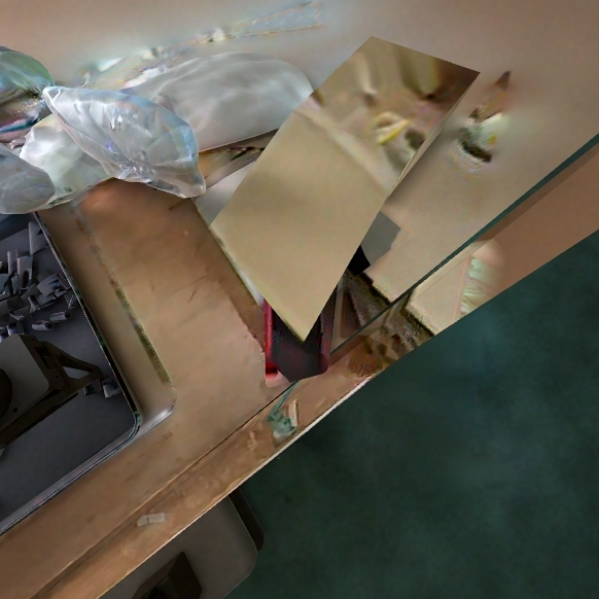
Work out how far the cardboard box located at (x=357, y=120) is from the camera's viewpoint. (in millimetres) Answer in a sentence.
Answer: Measured from the camera, the cardboard box located at (x=357, y=120) is 289 millimetres away.
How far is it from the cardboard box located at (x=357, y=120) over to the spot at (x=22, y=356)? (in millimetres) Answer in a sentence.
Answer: A string stretched from the cardboard box located at (x=357, y=120) to the spot at (x=22, y=356) would measure 448 millimetres.
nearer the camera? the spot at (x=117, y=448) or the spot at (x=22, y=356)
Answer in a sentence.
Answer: Out of the spot at (x=117, y=448) and the spot at (x=22, y=356), closest to the camera is the spot at (x=22, y=356).
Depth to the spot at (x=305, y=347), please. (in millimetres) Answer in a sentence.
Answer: The spot at (x=305, y=347) sits 303 millimetres from the camera.
